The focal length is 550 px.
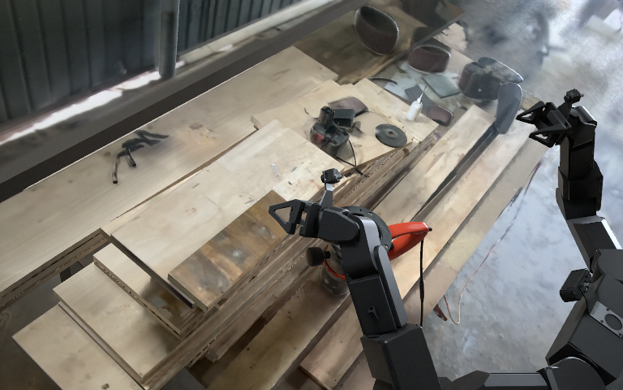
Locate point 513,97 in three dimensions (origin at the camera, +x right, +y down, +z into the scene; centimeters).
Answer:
(82.2, -39.8, 223.3)

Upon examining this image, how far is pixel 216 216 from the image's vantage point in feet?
3.869

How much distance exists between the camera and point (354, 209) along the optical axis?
1393 mm

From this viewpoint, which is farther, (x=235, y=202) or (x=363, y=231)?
(x=235, y=202)

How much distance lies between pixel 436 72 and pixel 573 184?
1065mm

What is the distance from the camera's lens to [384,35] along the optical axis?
7.857 ft

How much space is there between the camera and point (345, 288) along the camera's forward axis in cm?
145.4

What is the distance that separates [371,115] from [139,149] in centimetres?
71.2

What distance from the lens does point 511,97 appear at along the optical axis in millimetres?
2238

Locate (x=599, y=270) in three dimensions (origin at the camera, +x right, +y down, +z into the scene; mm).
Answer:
(704, 183, 1338)

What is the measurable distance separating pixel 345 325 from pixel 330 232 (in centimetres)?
56.9

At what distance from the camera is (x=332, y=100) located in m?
1.696

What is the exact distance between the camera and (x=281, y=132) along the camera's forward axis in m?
1.397

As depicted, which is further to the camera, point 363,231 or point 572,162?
point 572,162

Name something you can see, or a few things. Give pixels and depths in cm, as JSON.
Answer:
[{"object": "wooden plank", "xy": [255, 228], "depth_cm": 115.3}, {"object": "long plank", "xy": [304, 314], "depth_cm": 142.0}]

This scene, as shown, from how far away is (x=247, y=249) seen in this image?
1116mm

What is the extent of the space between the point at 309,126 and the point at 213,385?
0.750 m

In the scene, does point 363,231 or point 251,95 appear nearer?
point 363,231
